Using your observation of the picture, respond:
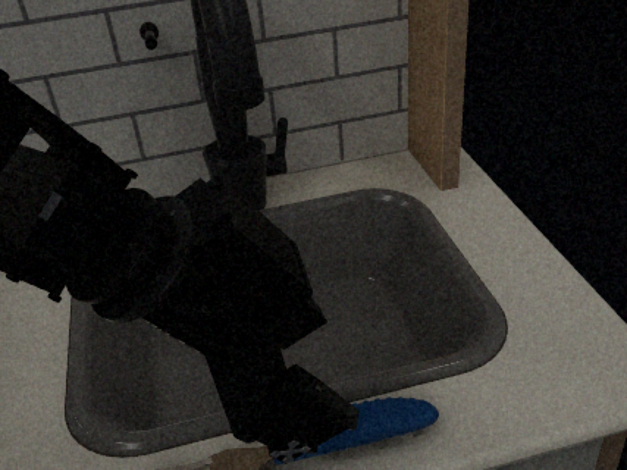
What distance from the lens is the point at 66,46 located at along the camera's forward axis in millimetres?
457

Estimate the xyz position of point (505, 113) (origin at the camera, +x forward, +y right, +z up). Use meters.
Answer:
(1.735, 0.491, 0.309)

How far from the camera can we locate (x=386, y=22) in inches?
19.87

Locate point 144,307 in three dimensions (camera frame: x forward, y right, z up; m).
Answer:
(0.204, -0.051, -0.022)

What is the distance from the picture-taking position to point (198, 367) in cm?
46.5

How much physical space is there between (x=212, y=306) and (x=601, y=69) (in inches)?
76.50

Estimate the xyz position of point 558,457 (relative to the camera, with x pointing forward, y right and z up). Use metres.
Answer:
(0.352, 0.127, -0.115)

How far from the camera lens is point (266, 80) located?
0.506m

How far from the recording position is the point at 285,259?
0.231 m

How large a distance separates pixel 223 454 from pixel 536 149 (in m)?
1.401

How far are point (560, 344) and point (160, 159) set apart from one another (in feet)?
1.032

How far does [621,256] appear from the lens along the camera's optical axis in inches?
49.00

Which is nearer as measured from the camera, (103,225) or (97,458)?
(103,225)

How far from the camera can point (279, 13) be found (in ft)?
1.579

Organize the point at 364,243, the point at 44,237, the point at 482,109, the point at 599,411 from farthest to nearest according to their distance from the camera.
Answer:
the point at 482,109 → the point at 364,243 → the point at 599,411 → the point at 44,237

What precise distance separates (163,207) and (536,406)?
0.227 meters

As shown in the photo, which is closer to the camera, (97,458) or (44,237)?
(44,237)

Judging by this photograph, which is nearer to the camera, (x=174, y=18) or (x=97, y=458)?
(x=97, y=458)

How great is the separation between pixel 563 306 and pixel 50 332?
1.030ft

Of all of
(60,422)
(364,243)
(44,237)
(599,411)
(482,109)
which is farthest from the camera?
(482,109)

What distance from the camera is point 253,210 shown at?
231 millimetres

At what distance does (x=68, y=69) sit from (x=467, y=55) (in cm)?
177.5

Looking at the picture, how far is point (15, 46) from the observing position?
449 mm
